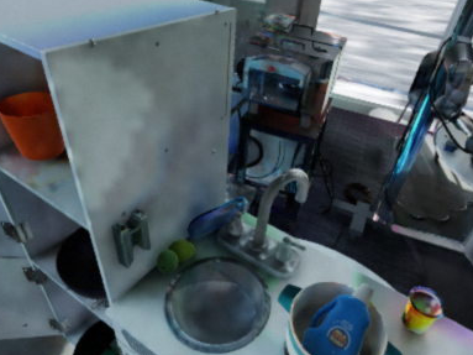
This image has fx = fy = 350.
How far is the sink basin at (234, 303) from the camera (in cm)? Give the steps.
Physical size: about 16.4 cm
Opposite edges: (180, 341), (253, 268)
Size in the image = sqrt((253 - 180)^2 + (341 - 268)^2) = 103 px
Depth = focal length * physical size / size in the image = 350 * 16.4 / 103 = 55.7 cm
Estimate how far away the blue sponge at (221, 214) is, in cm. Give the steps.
Physical size: about 12.1 cm
Opposite edges: (187, 231), (248, 202)
Size in the image = sqrt((248 - 187)^2 + (231 - 202)^2) = 68 px
Depth = focal length * physical size / size in the image = 350 * 12.1 / 68 = 62.3 cm
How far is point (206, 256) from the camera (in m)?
0.61
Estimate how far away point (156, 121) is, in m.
0.44
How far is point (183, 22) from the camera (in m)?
0.42
